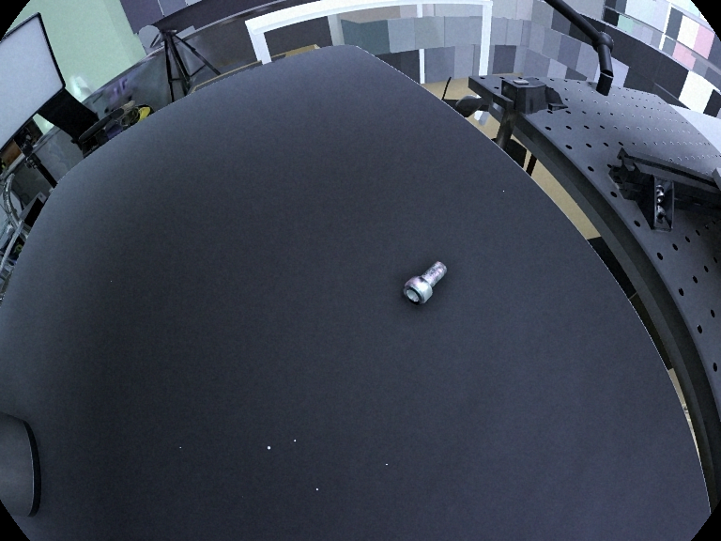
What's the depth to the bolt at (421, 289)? Around 5.2 in
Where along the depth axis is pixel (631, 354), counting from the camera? Around 4.2 in
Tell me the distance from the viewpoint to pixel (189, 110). Around 14.1 in
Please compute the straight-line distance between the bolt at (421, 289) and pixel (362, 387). Around 2.0 in
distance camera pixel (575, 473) Around 3.3 in
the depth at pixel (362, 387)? Around 4.9 in
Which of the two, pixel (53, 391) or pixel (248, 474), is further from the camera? Pixel (53, 391)
